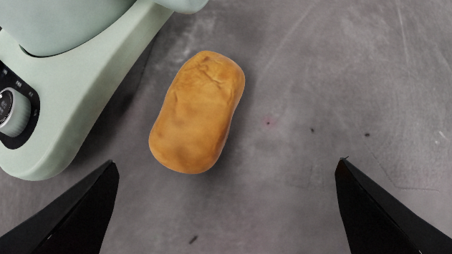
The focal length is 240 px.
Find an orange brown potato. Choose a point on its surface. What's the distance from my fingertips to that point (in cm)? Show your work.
Where the fingertips would meet: at (227, 174), depth ≈ 8.9 cm
Orange brown potato: at (183, 142), depth ≈ 13.2 cm
Ahead = object depth − fingertip depth = 13.2 − 8.9 = 4.3 cm
Right of the fingertips ≈ -2.5 cm
Down from the fingertips ≈ -0.5 cm
Straight-line distance = √(ahead² + right² + down²) = √(4.3² + (-2.5)² + (-0.5)²) = 5.0 cm
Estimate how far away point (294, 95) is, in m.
0.199
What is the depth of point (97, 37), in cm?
16.0
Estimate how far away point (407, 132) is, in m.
0.181
